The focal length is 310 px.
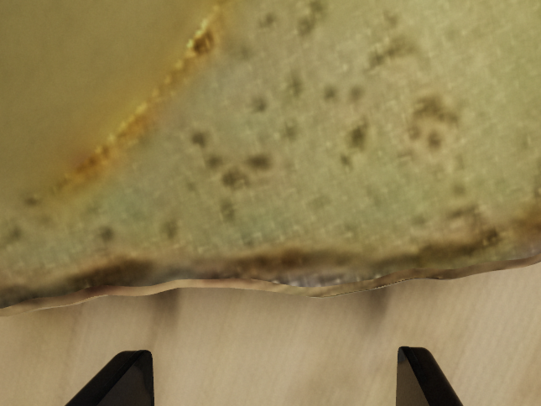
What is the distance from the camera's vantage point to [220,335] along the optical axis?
95 millimetres

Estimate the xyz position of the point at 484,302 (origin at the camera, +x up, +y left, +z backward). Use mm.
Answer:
(-29, -63, -83)

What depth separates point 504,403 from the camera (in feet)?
0.281

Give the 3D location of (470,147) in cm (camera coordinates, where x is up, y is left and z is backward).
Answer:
(0.9, -3.4, -4.8)

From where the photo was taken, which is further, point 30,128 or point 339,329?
point 339,329

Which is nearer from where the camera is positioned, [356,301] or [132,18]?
[132,18]

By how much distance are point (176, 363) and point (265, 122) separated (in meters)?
0.082

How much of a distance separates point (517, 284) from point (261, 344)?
0.077 m

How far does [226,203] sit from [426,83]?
39 mm

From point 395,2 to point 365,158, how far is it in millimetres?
25

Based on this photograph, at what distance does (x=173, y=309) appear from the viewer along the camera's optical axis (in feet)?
0.315

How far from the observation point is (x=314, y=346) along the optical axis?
0.092 m

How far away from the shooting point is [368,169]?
0.164ft

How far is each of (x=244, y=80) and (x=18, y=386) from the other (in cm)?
11.9

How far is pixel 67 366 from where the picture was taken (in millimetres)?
103

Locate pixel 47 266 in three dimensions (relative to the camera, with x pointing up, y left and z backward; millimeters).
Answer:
(-11, 37, -58)

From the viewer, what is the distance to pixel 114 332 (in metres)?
0.100

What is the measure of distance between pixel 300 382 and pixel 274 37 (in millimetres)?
93

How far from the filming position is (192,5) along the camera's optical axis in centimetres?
5.0

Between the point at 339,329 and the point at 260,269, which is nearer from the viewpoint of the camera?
the point at 260,269

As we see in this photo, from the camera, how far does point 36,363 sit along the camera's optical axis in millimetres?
104
